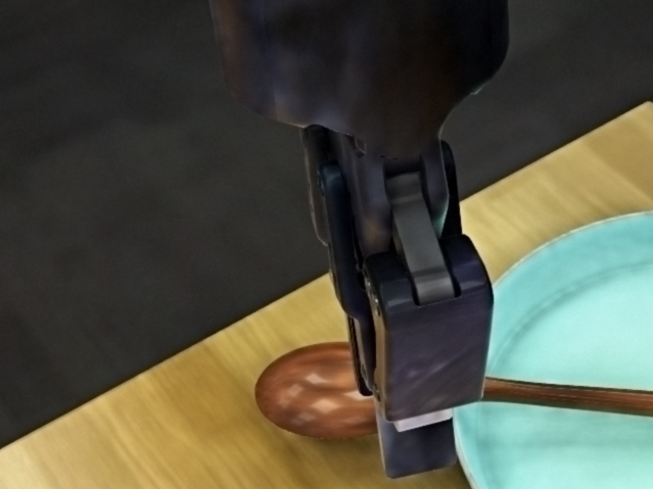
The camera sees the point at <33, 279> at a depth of 1.58 m.
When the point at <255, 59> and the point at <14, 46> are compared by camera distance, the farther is the point at <14, 46>.
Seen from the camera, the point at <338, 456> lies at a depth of 0.52 m.
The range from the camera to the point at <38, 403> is 1.46 m.
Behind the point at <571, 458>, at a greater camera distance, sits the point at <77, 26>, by 1.38 m.
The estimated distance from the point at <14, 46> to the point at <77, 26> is 0.08 m.
